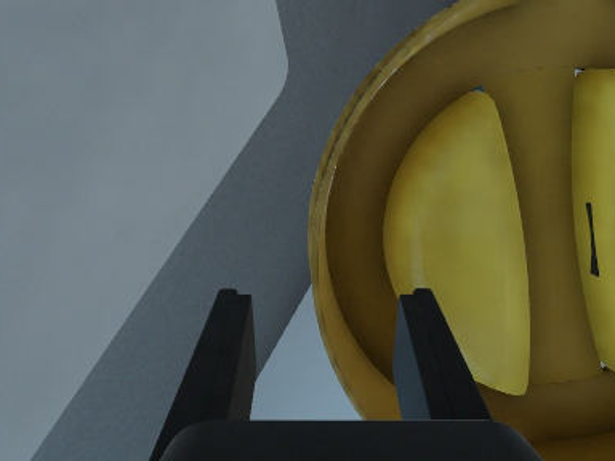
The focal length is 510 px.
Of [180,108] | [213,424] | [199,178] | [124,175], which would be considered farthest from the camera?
[199,178]

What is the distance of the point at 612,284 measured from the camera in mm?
143

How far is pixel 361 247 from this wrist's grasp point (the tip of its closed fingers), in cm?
5.3

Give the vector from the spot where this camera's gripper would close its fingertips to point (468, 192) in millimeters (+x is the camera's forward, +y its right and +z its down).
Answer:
(23, 40, -34)

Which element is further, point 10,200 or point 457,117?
point 10,200

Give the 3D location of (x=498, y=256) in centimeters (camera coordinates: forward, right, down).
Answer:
(14.1, 5.4, 0.7)

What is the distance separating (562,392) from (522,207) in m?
0.064

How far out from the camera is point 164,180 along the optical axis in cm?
62.7

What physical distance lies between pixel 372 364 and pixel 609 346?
0.073 meters

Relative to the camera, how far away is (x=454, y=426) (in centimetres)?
3.2

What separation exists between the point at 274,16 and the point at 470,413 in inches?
27.30

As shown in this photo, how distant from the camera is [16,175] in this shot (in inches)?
16.98

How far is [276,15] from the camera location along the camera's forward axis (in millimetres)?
693

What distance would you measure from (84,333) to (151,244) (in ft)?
0.442

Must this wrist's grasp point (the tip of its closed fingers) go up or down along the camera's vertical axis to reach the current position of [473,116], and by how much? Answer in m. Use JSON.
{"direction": "up", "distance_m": 0.054}

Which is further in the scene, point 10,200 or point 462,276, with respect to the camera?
point 10,200

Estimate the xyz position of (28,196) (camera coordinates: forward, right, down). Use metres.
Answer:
(0.452, -0.246, -0.030)

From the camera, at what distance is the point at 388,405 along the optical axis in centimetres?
14.9

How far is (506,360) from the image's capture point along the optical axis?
5.76 inches

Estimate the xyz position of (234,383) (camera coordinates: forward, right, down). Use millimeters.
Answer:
(87, -12, 26)

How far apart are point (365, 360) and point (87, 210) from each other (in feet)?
1.458

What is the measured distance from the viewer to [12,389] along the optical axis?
1.791ft

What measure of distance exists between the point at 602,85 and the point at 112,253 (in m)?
0.561

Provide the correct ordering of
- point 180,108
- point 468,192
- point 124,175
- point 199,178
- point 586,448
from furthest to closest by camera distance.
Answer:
1. point 199,178
2. point 180,108
3. point 124,175
4. point 586,448
5. point 468,192

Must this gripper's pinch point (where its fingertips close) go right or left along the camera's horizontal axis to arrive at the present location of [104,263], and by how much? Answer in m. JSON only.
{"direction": "left", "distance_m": 0.239}

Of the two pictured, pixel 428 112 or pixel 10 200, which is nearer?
pixel 428 112

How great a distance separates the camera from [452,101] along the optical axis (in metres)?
0.153
